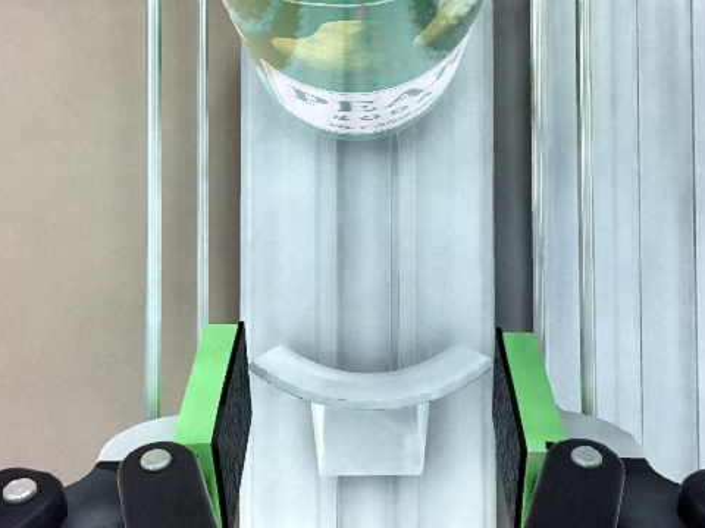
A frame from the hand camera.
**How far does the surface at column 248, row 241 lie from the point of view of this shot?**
Approximately 23.3 cm.

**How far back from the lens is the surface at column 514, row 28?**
Approximately 24.1 cm.

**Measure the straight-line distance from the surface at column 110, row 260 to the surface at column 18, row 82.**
Approximately 5.3 cm.

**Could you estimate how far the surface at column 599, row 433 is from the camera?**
Approximately 14.9 cm.

